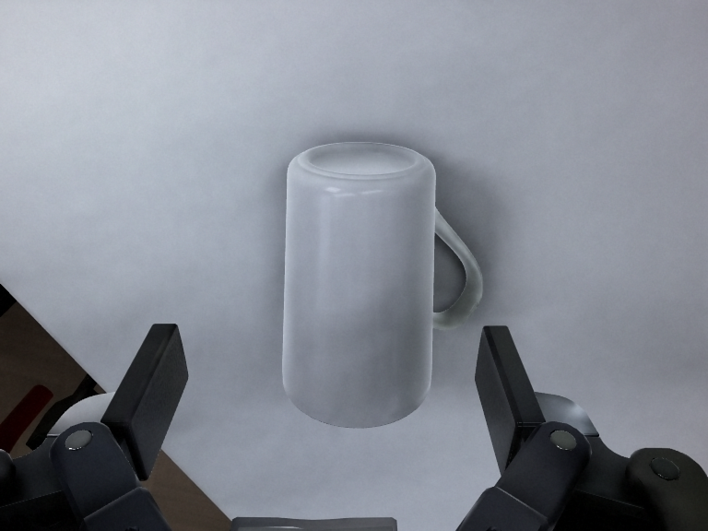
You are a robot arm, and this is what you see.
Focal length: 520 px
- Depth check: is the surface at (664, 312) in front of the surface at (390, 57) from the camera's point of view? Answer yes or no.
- no
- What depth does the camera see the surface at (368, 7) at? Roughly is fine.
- ~0.24 meters
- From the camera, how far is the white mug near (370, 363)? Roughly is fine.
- ~0.25 meters
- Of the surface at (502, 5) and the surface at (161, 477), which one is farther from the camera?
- the surface at (161, 477)
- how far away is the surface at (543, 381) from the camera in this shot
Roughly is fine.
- ~0.36 meters
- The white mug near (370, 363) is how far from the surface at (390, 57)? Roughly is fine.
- ~0.15 meters
